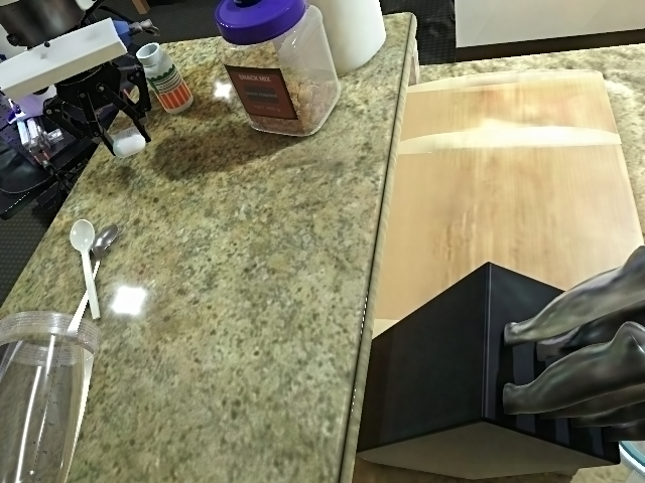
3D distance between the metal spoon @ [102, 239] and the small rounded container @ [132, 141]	14.1 centimetres
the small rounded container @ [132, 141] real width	4.4 centimetres
